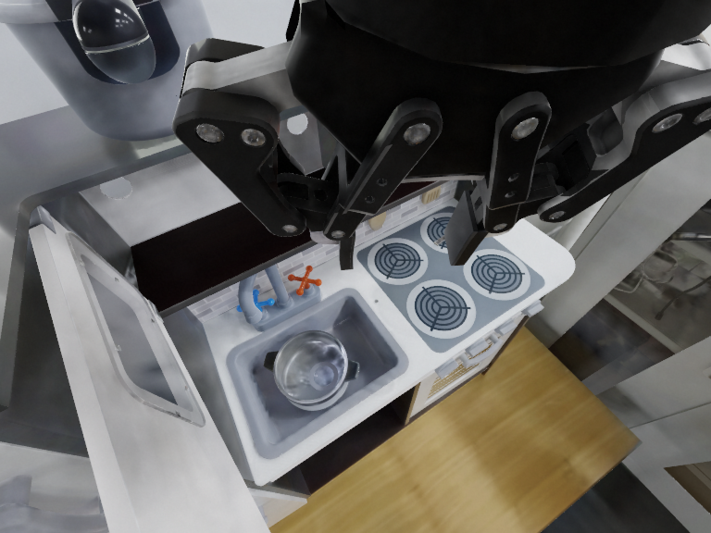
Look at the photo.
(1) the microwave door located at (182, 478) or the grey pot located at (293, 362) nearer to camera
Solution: The closer one is the microwave door.
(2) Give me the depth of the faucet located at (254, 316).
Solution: Looks like 43.4 cm.
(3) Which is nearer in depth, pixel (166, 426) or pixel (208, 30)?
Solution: Should be pixel (166, 426).
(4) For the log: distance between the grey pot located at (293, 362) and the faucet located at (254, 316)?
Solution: Just about 18.5 cm.
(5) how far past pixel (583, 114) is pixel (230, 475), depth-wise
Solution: Estimated 14.4 cm.
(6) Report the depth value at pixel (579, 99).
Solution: 7.5 cm.
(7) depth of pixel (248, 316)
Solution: Around 43.3 cm.
